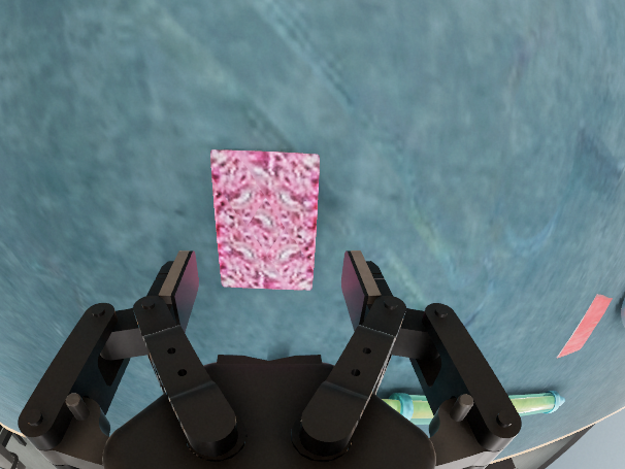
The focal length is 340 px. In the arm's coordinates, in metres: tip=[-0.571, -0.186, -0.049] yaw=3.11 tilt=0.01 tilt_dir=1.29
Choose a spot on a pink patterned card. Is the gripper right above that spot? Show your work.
Pink patterned card: at (260, 196)
Spot straight below the gripper: (270, 231)
Error right in the picture: about -0.005 m
Error up in the picture: about 0.022 m
Picture right, in the arm's axes = (cos(yaw), sin(yaw)) = (cos(3.11), sin(3.11)) = (-1.000, 0.032)
Picture up, in the arm's axes = (-sin(yaw), cos(yaw)) = (-0.032, -1.000)
Move = error right * picture right + error up * picture up = -0.005 * (-1.000, 0.032) + 0.022 * (-0.032, -1.000) = (0.004, -0.022) m
New position = tip + move = (-0.571, -0.186) + (0.004, -0.022) = (-0.567, -0.208) m
Distance to move = sqrt(0.004^2 + (-0.022)^2) = 0.022 m
Lined up (within 0.02 m)? 0.022 >= 0.02, so no
